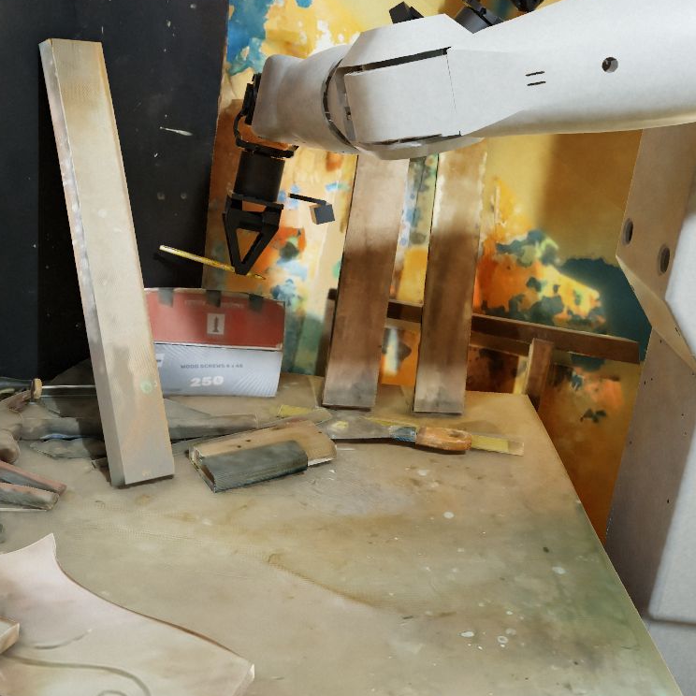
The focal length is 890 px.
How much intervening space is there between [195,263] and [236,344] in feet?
0.45

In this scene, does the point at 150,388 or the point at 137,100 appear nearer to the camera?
the point at 150,388

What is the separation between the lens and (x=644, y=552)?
3.212 feet

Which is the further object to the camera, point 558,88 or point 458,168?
point 458,168

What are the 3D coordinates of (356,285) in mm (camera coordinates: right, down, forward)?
(12, -82, 1164)

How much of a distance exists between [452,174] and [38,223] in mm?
528

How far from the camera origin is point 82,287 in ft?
3.14

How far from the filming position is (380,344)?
1167 millimetres

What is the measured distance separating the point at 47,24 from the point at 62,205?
0.21 m

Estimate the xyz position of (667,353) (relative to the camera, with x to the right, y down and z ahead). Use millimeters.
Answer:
(347, 5, 971)

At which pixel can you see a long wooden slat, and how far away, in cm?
[134,428], 95.2 cm

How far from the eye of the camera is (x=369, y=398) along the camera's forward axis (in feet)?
3.83

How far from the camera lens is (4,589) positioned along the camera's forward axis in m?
0.69

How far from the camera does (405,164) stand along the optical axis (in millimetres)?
1173

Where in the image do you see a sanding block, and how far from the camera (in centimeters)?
(227,456), 99.4 centimeters

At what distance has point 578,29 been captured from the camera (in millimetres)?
612

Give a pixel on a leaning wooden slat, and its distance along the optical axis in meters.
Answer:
(442, 261), 1.179 meters

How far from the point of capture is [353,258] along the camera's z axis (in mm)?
1165

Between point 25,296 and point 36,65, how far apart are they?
0.27 m

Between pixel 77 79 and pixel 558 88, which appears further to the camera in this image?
pixel 77 79
